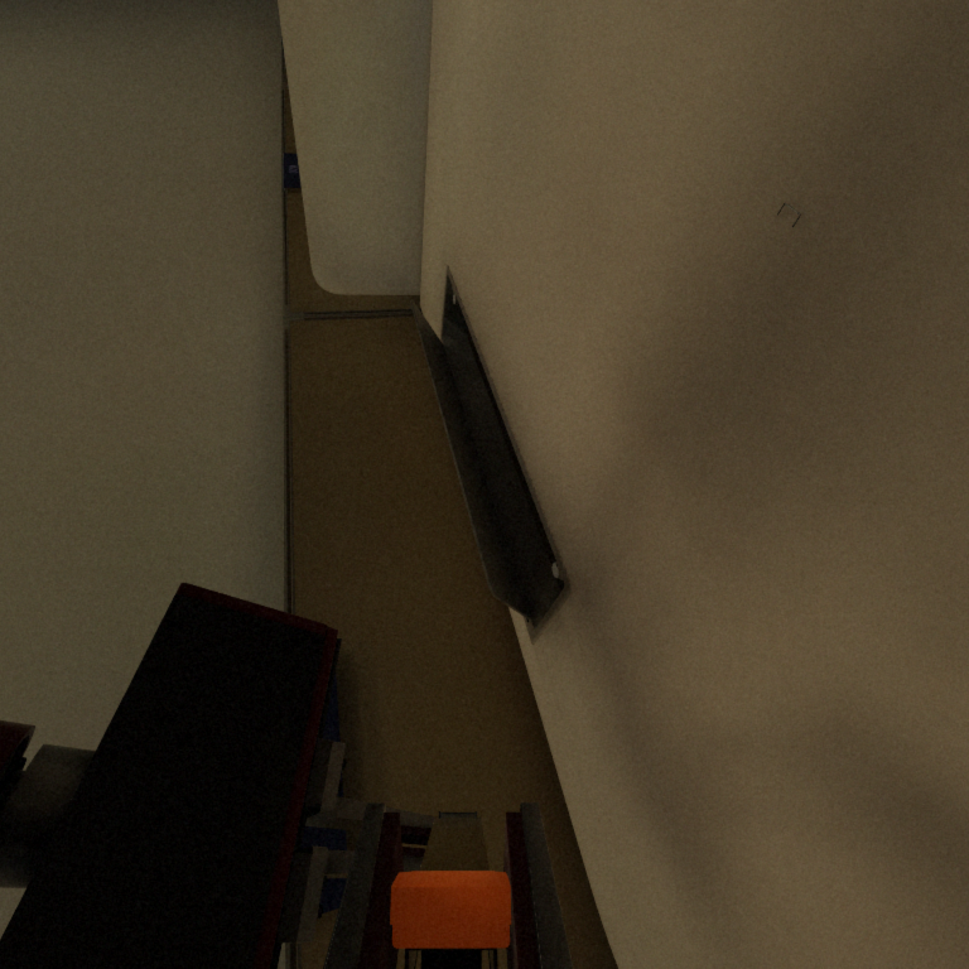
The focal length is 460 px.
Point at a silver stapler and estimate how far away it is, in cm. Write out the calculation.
Location: (471, 901)
Endpoints: (391, 890), (510, 890)
Size in the image = 510 − 391 = 119 px
Physical size ≈ 2.0 cm
Depth = focal length × physical size ÷ size in the image = 460 × 2.0 ÷ 119 = 7.7 cm
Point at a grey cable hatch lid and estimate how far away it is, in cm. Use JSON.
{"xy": [487, 535], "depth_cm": 47.1}
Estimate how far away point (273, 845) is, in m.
0.16
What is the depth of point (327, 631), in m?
0.22
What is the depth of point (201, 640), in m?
0.19
